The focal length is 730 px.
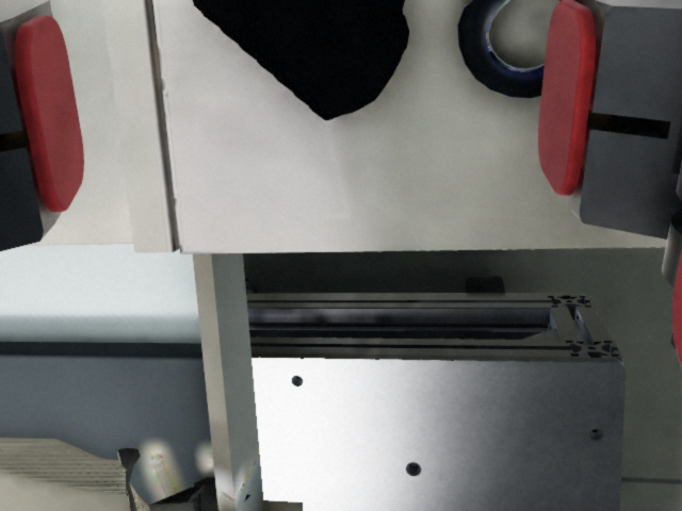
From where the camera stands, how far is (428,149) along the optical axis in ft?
0.72

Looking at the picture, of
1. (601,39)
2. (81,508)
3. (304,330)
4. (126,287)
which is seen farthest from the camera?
(304,330)

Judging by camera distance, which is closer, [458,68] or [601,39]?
[601,39]

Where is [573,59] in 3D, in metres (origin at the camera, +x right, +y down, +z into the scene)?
(0.041, -0.034, 0.129)

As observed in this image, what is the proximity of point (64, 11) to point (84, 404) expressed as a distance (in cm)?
24.3

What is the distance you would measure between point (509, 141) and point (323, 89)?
6.0 centimetres

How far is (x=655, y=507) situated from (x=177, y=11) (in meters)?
1.03

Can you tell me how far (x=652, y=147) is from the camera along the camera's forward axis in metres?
0.12

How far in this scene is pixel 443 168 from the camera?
0.22 m

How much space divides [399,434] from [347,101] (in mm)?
456

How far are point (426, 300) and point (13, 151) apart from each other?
24.96 inches

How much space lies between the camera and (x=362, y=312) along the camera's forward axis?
28.57 inches

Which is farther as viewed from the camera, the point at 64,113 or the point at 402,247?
the point at 402,247

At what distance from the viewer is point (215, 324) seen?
365 mm

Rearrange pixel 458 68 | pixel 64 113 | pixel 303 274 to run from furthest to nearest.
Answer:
pixel 303 274
pixel 458 68
pixel 64 113

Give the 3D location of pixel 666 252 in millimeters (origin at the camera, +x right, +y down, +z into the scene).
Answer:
(52, 0, 118)

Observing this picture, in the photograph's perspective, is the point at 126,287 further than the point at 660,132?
Yes

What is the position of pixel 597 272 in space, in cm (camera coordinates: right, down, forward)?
(33.2, 2.1, 95.7)

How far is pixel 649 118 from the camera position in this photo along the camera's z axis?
0.12 meters

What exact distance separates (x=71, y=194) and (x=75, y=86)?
0.392ft

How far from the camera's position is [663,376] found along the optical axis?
3.206 feet

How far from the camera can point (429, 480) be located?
0.61 m

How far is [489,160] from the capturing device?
8.60 inches
